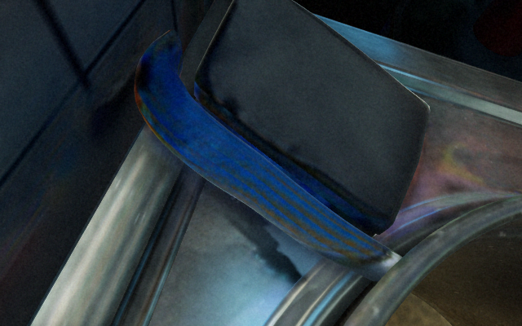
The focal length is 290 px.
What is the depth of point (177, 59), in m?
0.162
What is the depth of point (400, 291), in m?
0.110
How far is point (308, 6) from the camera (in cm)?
113.2
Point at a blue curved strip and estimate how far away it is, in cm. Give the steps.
Pixel: (261, 183)
Opposite edges: (140, 58), (355, 272)
Span in pixels = √((355 - 140)² + (272 - 58)²) = 303 px
Actual span ≈ 14.5 cm
Depth = focal length × actual span / span in pixels = 290 × 14.5 / 303 = 13.9 cm
